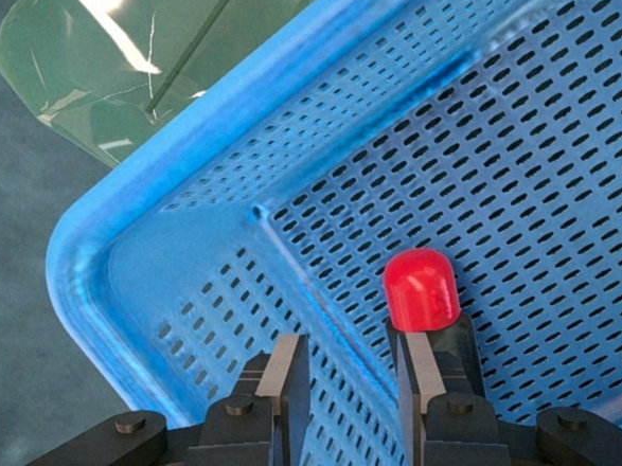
left/right shift for the spot at pixel column 284, row 260: left: 1.4 inches
left/right shift for the blue basket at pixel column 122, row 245: left: 3.2 inches
left/right shift for the spot at pixel column 144, row 253: left: 3.1 inches
remaining stroke from the gripper tips to the blue basket: 2.7 inches
wrist-cam vertical offset from the tool axis to the blue basket: up: 0.7 inches
